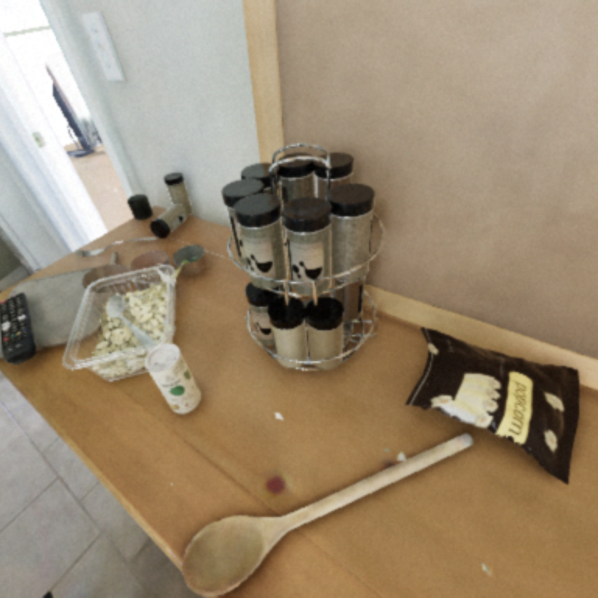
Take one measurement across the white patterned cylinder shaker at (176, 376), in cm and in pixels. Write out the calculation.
Real size ≈ 3.8 cm
Edge pixels: (159, 386), (189, 370)
Size in pixels = √((189 − 159)² + (386 − 370)²) = 34 px
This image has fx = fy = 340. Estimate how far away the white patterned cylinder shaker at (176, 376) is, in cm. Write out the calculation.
Distance from the camera = focal length × real size ÷ size in pixels = 340 × 3.8 ÷ 34 = 38.0 cm
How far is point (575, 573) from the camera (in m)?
0.276
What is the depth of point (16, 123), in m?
1.294
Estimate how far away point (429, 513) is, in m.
0.319
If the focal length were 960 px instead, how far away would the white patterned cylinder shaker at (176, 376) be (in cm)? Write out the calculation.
Distance from the camera = focal length × real size ÷ size in pixels = 960 × 3.8 ÷ 34 = 107.3 cm
